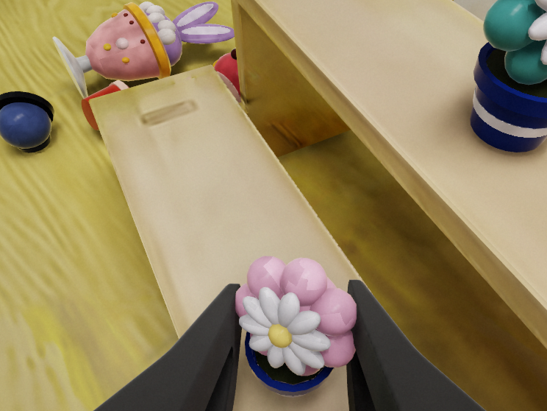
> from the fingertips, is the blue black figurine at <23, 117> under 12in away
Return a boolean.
true
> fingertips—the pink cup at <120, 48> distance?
It measures 21.4cm.
